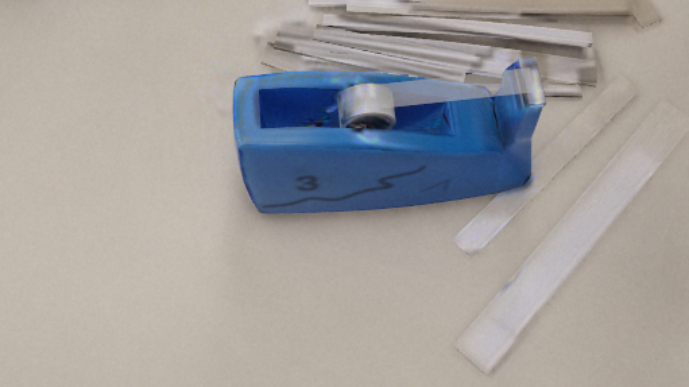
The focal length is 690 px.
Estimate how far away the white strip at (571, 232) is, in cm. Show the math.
True size ≈ 2.9 cm
Edge pixels: (559, 222), (591, 249)
Size in pixels = √((591 − 559)² + (249 − 222)²) = 42 px
Distance = focal length × true size / size in pixels = 690 × 2.9 / 42 = 47.6 cm
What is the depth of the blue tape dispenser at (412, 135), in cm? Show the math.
True size ≈ 19.7 cm
Edge pixels: (234, 146), (535, 128)
Size in pixels = √((535 − 234)² + (146 − 128)²) = 302 px
Distance = focal length × true size / size in pixels = 690 × 19.7 / 302 = 45.0 cm
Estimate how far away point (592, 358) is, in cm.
47.9
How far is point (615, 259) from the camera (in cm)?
50.4
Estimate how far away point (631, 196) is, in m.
0.52
